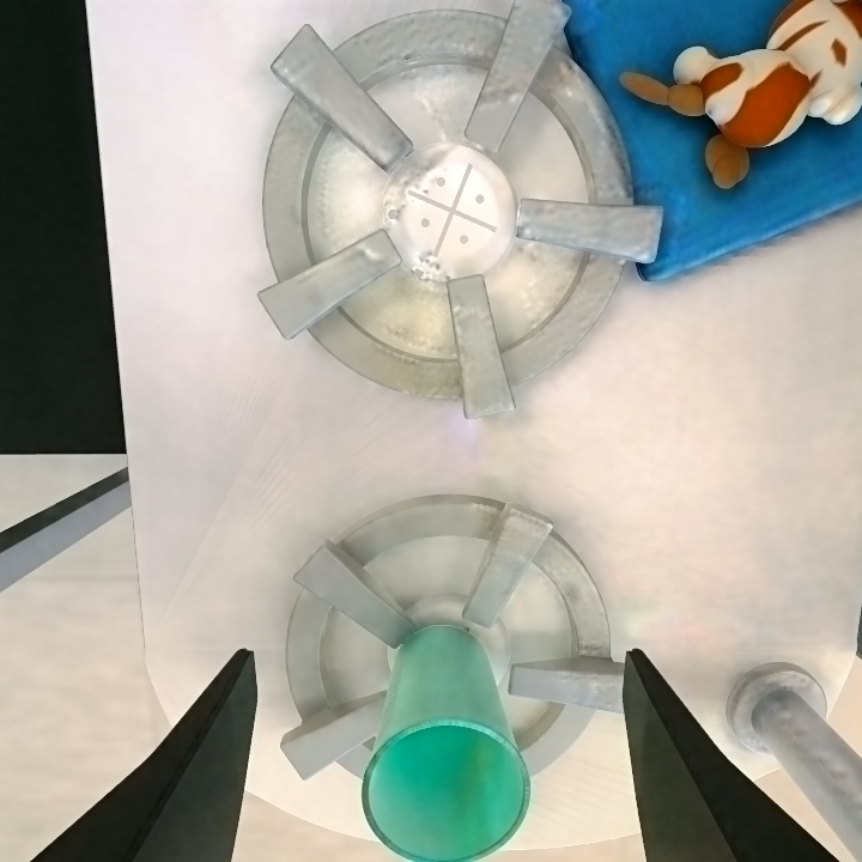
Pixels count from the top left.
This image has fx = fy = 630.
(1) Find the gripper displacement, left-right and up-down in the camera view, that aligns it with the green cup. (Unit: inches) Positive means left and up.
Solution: (+0.0, -3.6)
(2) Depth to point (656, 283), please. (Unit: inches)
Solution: 9.4
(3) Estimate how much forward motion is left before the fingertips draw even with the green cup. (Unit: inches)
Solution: 3.5
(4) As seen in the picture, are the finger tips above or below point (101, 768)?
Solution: above
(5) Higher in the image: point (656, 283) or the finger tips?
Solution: point (656, 283)
